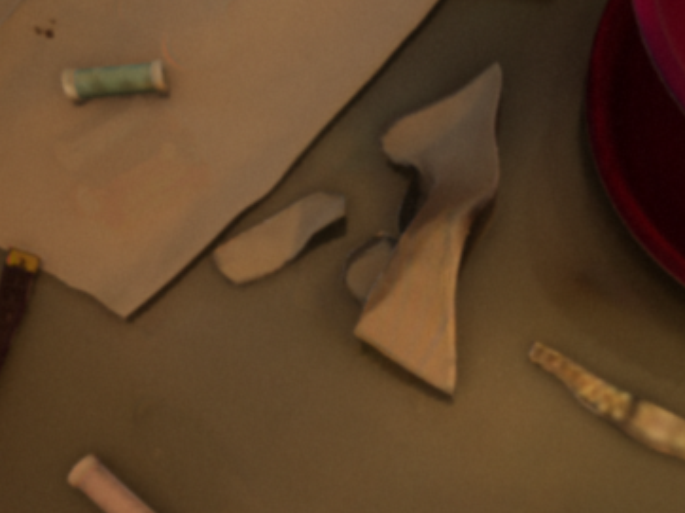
### Please estimate the real-world length of the cream offcut at pixel (262, 254), taking its longest visible dimension. In millimetres, please. Just the number.
78

### Work out how far the long fabric offcut at pixel (672, 436) is from the camera's viewpoint. In millimetres, please. Just the number.
404

### how far apart the mint green thread spool at pixel (137, 76) and the crumpled cream fabric offcut at pixel (441, 237)
In millimetres, please. Just the number.
201

